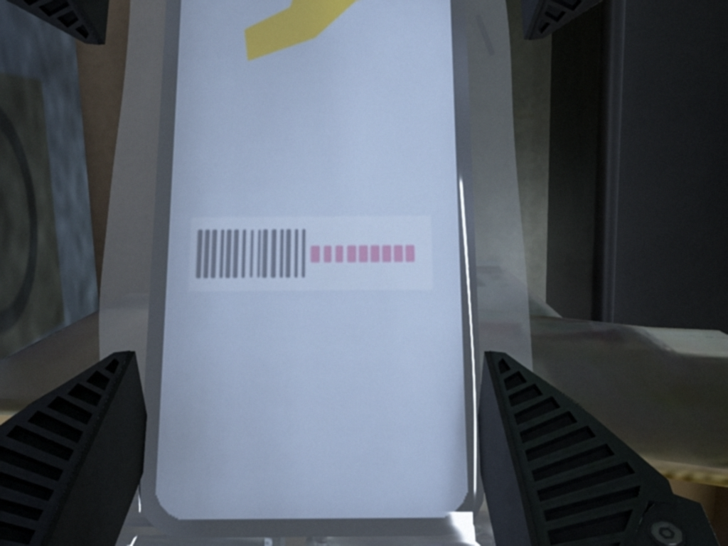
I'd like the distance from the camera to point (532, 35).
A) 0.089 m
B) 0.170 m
B
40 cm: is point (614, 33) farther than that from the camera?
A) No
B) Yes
B
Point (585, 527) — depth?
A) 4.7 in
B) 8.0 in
A
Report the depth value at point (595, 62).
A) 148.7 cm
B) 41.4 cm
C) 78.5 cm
C
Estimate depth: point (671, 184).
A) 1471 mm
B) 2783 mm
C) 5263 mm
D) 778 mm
D
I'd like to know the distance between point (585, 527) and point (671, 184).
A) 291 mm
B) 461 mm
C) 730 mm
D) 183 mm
C
